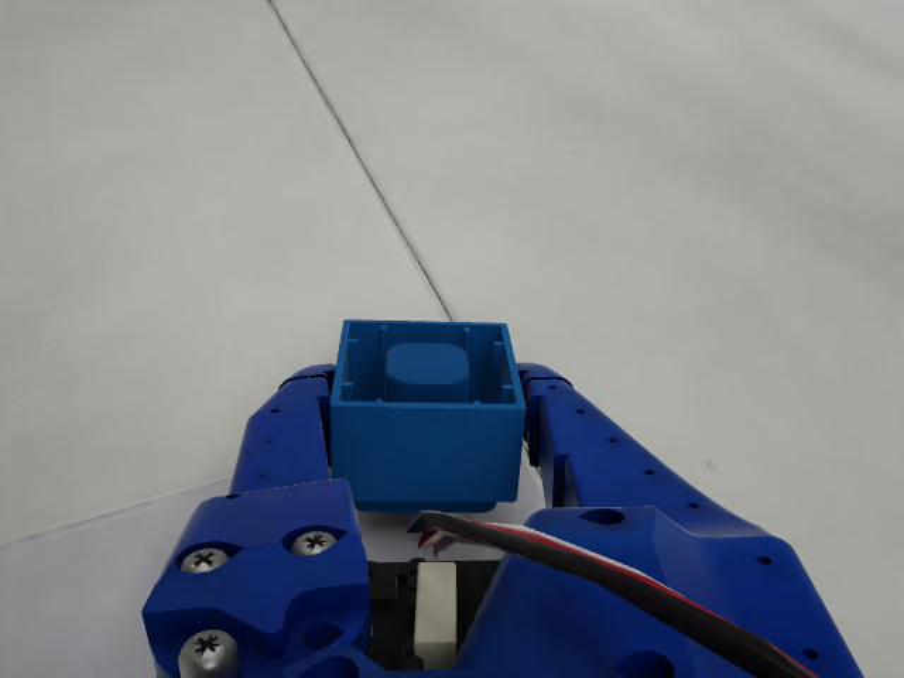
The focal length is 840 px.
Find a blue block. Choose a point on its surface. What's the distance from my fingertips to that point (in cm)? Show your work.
Where the fingertips would meet: at (439, 377), depth ≈ 16.0 cm
Blue block: at (396, 425), depth ≈ 13.7 cm
Forward = object depth − fingertip depth = 13.7 − 16.0 = -2.3 cm
Right of the fingertips ≈ -0.7 cm
Down from the fingertips ≈ 0.7 cm
Total distance = √(forward² + right² + down²) = √((-2.3)² + (-0.7)² + 0.7²) = 2.5 cm
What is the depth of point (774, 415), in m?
0.19
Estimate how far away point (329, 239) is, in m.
0.23
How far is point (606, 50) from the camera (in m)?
0.32
